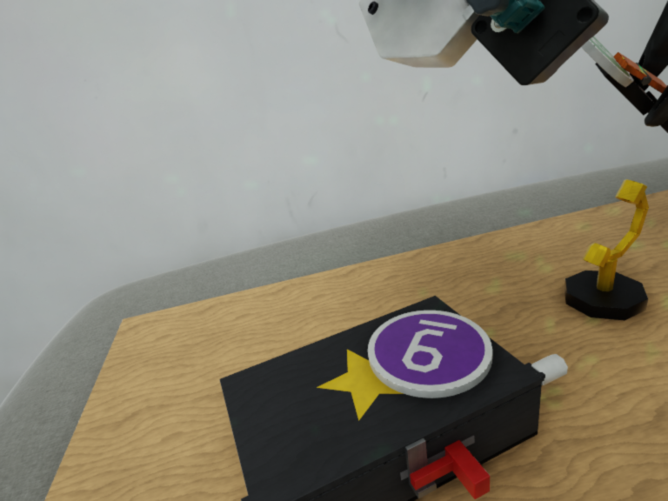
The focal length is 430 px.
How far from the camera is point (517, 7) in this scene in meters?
0.122

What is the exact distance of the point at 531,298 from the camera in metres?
0.310

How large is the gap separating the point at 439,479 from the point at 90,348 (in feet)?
1.050

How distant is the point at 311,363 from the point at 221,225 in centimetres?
46.4

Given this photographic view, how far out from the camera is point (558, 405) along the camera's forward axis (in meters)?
0.225

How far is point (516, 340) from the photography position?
273 mm

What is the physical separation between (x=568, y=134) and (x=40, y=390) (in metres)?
0.781

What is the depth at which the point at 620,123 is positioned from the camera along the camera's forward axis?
2.358 ft

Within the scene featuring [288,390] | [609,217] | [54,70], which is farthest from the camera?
[54,70]

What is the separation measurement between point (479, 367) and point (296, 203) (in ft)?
1.625

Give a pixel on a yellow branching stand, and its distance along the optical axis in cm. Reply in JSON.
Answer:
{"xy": [624, 294], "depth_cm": 28.2}

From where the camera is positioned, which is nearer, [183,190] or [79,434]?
[79,434]

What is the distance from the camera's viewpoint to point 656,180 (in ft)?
1.635

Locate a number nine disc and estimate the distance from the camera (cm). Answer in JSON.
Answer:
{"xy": [460, 346], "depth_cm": 21.5}

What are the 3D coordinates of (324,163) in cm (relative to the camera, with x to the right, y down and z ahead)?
(-1.4, -13.1, 64.5)

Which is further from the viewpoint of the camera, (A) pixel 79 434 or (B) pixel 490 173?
(B) pixel 490 173

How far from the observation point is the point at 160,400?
275 mm

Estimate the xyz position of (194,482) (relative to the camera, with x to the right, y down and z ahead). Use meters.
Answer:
(-0.071, 0.118, 0.218)

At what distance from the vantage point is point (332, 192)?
2.186ft
